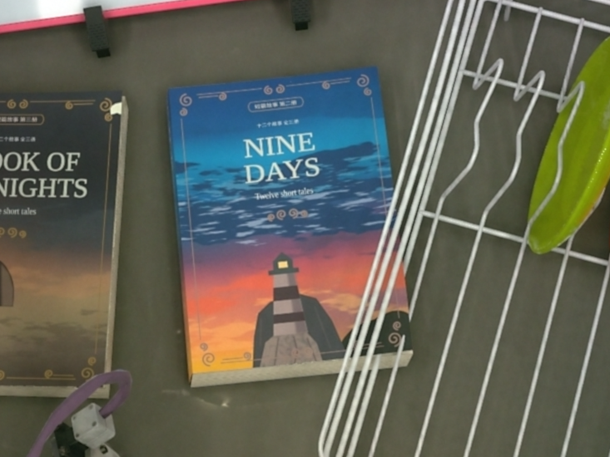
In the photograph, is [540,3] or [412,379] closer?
[412,379]

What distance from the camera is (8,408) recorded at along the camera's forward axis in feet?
4.06

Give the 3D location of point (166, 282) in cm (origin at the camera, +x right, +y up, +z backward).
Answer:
(-9.4, -3.7, -126.8)

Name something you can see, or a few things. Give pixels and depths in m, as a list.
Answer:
- white wire dish rack (470,38): 1.301 m
- black stand (97,32): 1.301 m

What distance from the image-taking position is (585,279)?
1269 mm

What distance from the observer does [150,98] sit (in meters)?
1.32

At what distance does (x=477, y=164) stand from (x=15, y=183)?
12.52 inches

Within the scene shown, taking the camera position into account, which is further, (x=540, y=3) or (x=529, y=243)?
(x=540, y=3)

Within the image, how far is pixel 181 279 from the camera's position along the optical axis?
4.145ft

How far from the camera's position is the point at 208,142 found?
4.186ft

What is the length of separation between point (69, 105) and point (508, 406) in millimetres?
363

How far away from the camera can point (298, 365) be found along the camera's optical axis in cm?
122.5

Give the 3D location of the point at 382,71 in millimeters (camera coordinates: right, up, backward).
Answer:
(55, 112, -1323)

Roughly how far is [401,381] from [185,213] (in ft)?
0.60

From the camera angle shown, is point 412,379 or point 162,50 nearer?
point 412,379

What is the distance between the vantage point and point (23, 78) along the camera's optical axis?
1.32 metres

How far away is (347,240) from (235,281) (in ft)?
0.26

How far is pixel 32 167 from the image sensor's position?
127.2 cm
